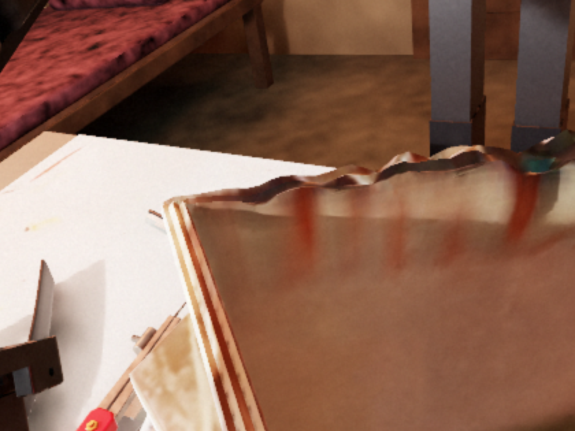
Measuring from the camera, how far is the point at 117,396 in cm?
27.2

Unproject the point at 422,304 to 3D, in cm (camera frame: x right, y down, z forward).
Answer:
(2.6, 1.8, 12.5)

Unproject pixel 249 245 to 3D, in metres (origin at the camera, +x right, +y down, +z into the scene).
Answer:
(-0.007, 0.005, 0.105)

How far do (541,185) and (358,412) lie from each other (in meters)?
0.063

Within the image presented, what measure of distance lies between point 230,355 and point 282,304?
46 millimetres

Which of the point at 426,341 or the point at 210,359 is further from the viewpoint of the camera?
the point at 426,341

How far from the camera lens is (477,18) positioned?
71.7 centimetres

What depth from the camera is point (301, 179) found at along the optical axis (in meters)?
0.105

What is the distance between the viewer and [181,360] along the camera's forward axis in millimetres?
74

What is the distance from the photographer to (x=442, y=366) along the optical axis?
0.137m

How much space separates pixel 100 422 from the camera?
0.852 feet

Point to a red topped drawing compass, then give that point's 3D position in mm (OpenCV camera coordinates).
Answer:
[101, 419], at (-83, 91, 261)

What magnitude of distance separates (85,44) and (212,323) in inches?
75.34

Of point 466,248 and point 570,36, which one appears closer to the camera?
point 466,248

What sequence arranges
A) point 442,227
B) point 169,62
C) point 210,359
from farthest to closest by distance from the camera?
point 169,62
point 442,227
point 210,359

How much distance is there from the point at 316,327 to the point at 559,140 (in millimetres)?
56

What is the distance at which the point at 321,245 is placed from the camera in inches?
4.29

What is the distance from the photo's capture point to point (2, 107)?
144.6cm
